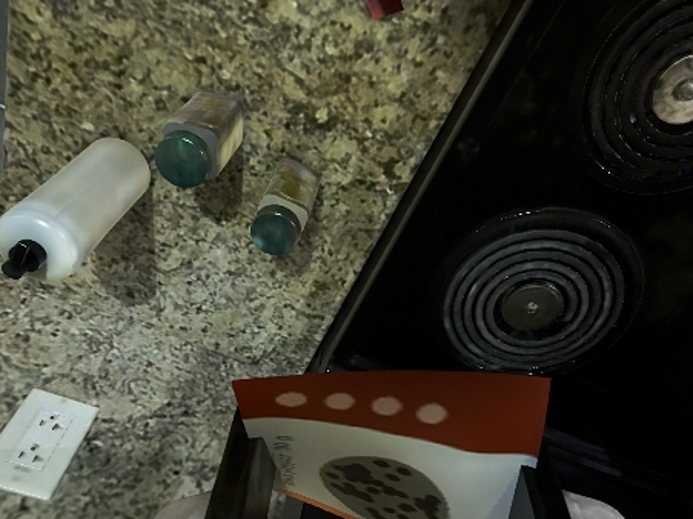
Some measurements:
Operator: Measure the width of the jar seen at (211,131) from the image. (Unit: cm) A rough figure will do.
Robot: 6 cm
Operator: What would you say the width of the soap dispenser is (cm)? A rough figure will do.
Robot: 6 cm
